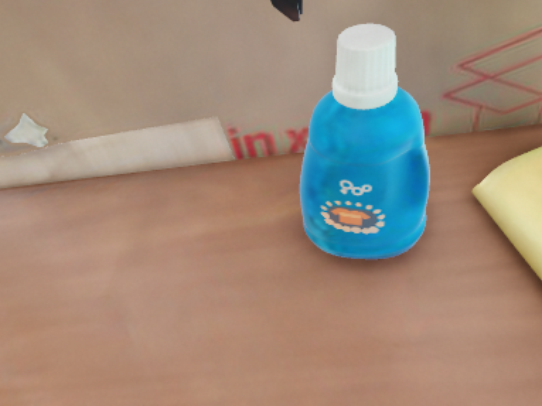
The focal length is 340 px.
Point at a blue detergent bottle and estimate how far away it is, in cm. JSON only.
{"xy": [340, 167], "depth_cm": 14.4}
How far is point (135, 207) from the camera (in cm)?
25.0
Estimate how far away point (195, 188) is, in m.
0.255
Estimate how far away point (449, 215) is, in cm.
21.1
